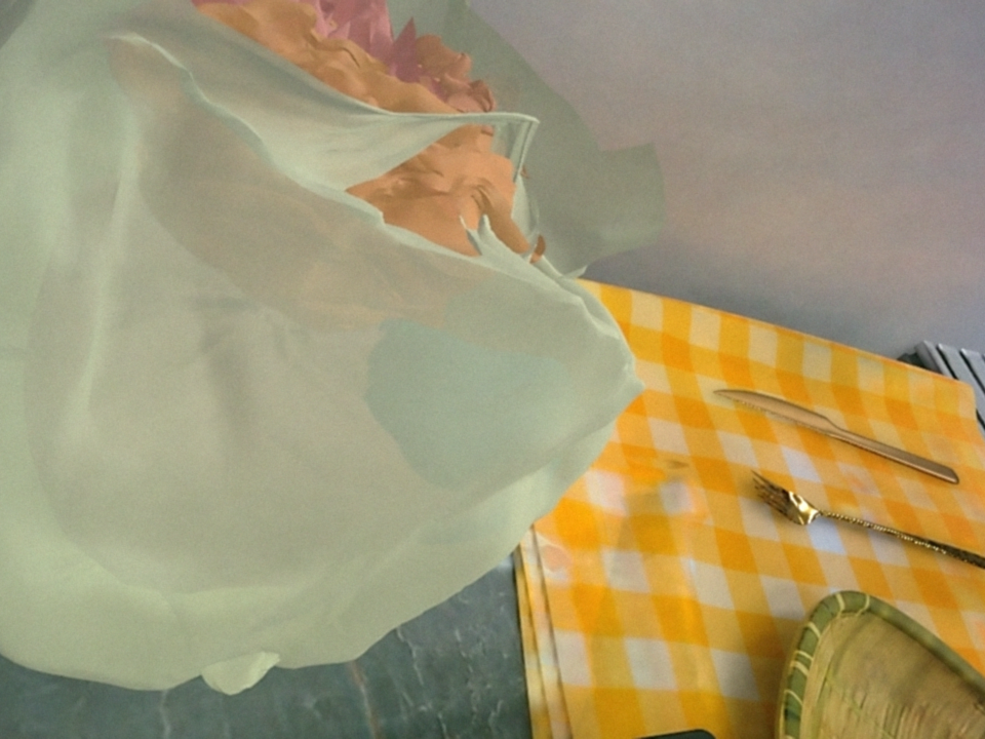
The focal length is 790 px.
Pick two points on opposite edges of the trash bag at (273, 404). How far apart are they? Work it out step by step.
Real span ≈ 22.9 cm
Endpoints: (273, 51), (273, 666)
Span in the image = 666 − 51 = 615 px
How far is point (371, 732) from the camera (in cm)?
34.3
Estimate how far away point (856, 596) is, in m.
0.440
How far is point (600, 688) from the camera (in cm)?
38.6
